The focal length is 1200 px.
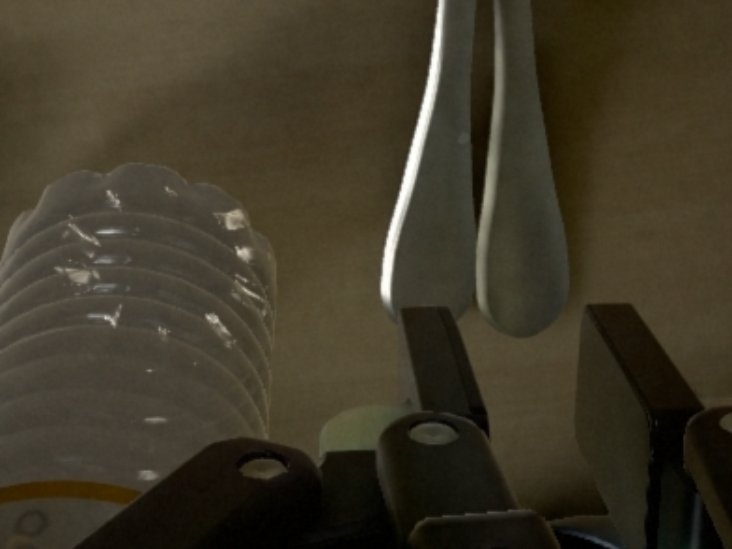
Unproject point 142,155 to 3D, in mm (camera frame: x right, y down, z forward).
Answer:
(-51, -27, 272)

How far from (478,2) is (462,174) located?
0.127 ft

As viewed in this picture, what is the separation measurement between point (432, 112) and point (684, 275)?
0.087m

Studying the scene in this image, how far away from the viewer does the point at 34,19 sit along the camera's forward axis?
25.0cm

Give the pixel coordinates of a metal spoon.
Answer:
(413, 256)

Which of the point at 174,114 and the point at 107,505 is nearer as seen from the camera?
the point at 107,505

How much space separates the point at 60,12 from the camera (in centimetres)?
24.9

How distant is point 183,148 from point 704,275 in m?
0.132

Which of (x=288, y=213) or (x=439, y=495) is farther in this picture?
(x=288, y=213)

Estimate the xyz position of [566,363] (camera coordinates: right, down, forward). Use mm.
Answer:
(53, 24, 318)

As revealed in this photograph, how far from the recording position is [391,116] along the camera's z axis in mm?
268

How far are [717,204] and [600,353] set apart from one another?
141 mm

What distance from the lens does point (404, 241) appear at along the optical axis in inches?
11.21

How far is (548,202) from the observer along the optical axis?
11.01 inches

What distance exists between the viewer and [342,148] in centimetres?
27.3

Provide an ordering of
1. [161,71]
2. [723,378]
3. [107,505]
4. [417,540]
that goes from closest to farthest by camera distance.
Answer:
1. [417,540]
2. [107,505]
3. [161,71]
4. [723,378]

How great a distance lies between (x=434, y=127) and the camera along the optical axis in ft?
0.846

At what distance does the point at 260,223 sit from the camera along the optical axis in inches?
11.23
